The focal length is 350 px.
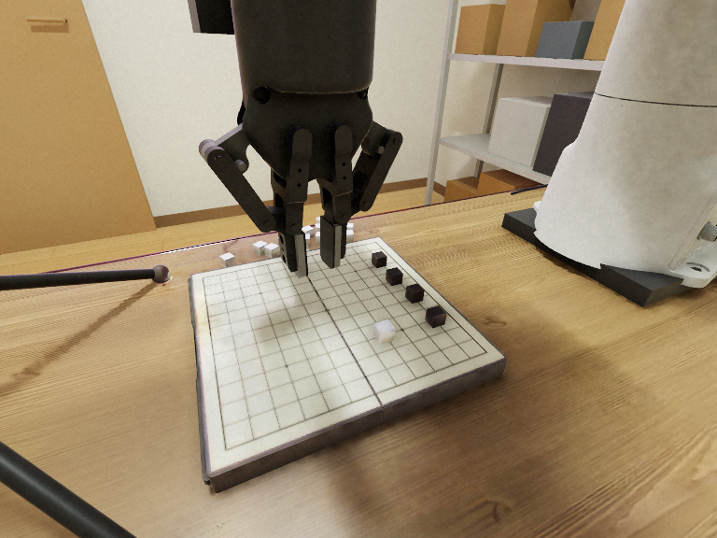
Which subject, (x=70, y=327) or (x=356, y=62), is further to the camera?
(x=70, y=327)

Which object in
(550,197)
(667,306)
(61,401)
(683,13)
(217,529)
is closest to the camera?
(217,529)

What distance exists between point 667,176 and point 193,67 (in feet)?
6.78

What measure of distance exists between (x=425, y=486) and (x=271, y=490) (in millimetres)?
78

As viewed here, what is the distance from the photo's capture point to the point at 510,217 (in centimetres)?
41.6

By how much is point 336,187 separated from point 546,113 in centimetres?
147.3

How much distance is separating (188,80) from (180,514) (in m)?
2.10

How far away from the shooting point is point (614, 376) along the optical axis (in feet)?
0.79

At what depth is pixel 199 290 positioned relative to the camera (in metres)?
0.29

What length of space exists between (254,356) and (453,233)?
0.28 meters

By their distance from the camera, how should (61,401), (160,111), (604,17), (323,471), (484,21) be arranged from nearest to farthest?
1. (323,471)
2. (61,401)
3. (604,17)
4. (484,21)
5. (160,111)

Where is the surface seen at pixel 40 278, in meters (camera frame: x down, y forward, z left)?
(0.006, 0.231, 0.209)

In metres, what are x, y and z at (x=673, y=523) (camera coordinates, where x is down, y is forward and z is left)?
(0.121, 0.167, -0.150)

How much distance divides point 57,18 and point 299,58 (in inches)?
77.87

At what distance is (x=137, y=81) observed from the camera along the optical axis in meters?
1.71

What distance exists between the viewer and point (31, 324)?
27.6 cm

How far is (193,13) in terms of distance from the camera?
212 millimetres

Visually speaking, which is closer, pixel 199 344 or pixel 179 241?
pixel 199 344

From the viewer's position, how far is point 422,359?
23.1 centimetres

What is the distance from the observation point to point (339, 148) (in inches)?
8.41

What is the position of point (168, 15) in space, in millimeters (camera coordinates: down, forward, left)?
(-1182, 1633, 886)

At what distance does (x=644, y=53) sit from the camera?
267mm
